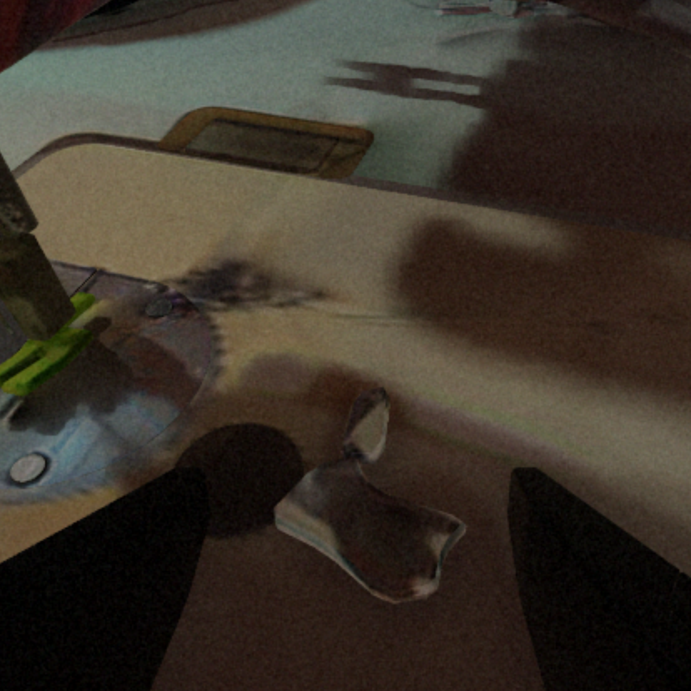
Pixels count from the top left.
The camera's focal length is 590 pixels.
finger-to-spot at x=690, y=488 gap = 64 millimetres
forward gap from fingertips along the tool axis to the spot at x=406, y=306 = 56 millimetres
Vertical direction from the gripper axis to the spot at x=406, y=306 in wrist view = Up
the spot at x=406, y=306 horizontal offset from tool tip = Right by 8 millimetres
